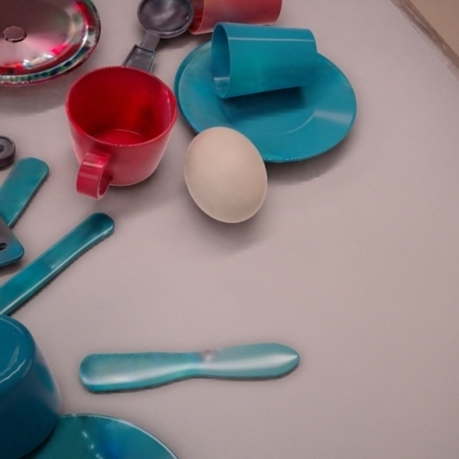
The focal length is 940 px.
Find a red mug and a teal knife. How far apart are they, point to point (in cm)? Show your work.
Red mug: pixel (134, 136), depth: about 52.5 cm
Teal knife: pixel (132, 372), depth: about 43.5 cm
Offset across the image: about 11.9 cm
Depth offset = 52.5 - 43.5 = 9.0 cm
Total distance = sqrt(offset across the image^2 + depth offset^2) = sqrt(11.9^2 + 9.0^2) = 14.9 cm
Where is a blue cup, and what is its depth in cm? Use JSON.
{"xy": [233, 67], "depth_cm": 51.4}
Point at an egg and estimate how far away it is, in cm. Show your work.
Position in the image: (235, 178)
Edge pixels: (203, 130), (247, 218)
Apparent span = sqrt((247 - 203)^2 + (218 - 130)^2) = 98 px
Real span: about 5.2 cm
Distance from the camera = focal length * real span / apparent span = 940 * 5.2 / 98 = 49.9 cm
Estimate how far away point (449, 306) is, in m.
0.485
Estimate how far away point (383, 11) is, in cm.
62.4
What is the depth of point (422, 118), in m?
0.568
